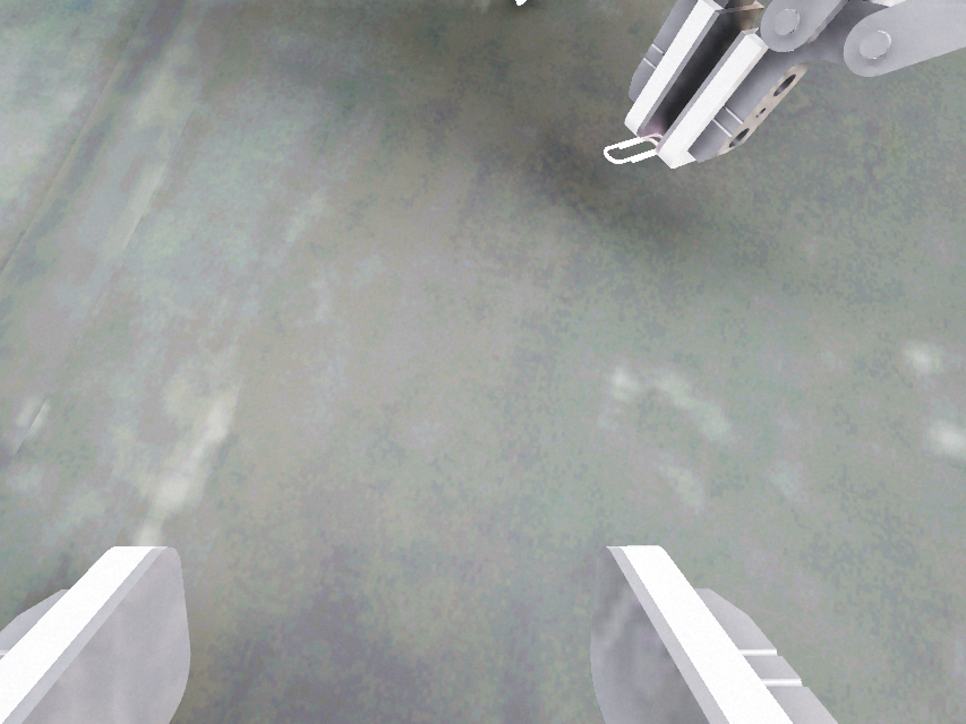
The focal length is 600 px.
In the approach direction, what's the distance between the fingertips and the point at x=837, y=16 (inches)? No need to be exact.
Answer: It's 3 in.
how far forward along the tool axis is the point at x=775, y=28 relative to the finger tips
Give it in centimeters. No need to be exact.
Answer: 8 cm forward.
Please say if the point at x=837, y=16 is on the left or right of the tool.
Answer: Looks like right.
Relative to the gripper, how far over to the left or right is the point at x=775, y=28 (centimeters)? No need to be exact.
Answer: Should be 8 cm to the right.
